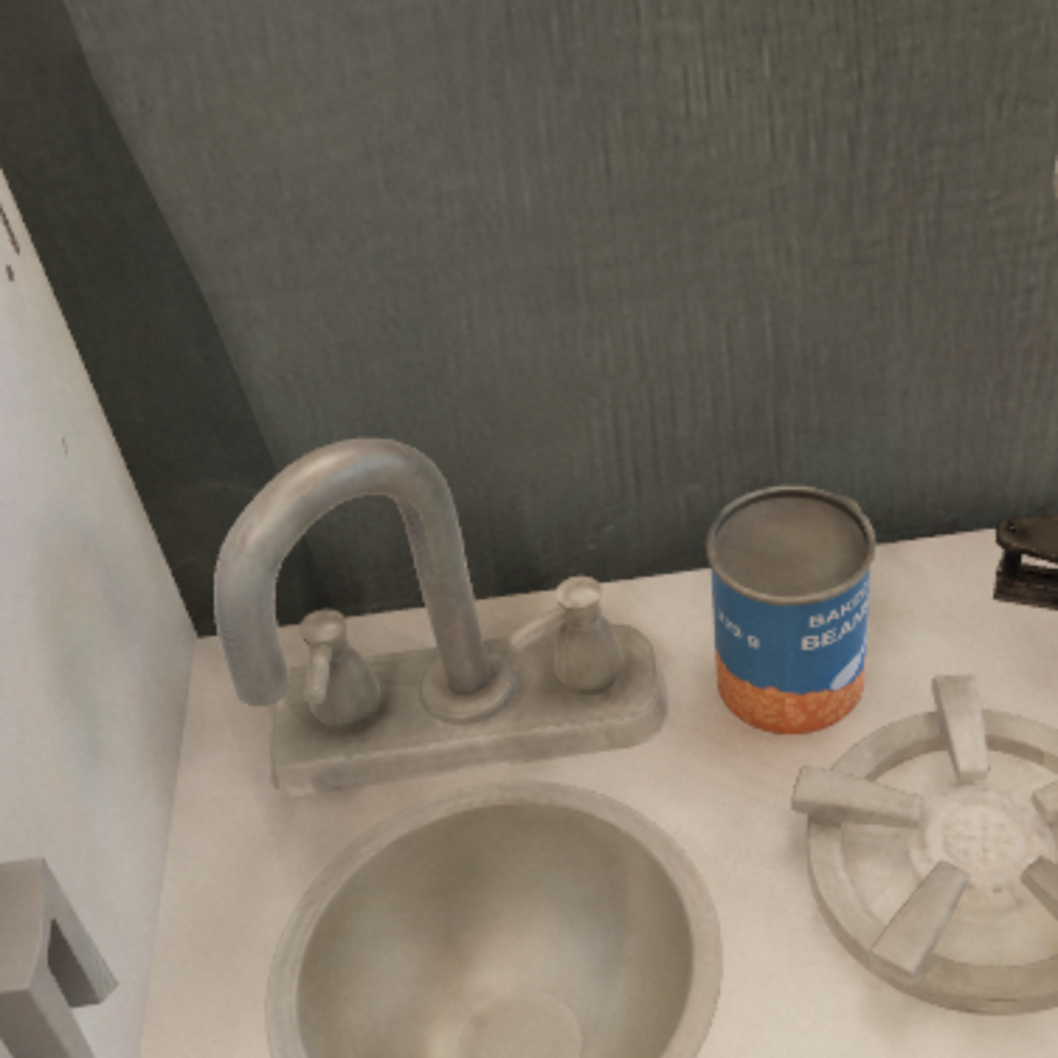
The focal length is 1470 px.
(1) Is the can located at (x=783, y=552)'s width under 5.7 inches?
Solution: Yes.
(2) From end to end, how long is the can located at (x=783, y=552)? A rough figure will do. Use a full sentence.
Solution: Measured along its longest side, the can located at (x=783, y=552) is about 4 inches.
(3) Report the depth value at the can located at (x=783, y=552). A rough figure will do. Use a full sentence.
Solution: From the viewpoint of this photo, the can located at (x=783, y=552) is 22 inches away.
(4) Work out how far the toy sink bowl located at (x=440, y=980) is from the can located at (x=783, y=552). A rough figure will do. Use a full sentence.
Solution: A straight line from the toy sink bowl located at (x=440, y=980) to the can located at (x=783, y=552) would be 8 inches long.
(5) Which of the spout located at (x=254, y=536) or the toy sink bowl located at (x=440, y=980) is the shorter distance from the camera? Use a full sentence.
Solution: Comparing how far the spout located at (x=254, y=536) and the toy sink bowl located at (x=440, y=980) are from the camera, the nearer is the spout.
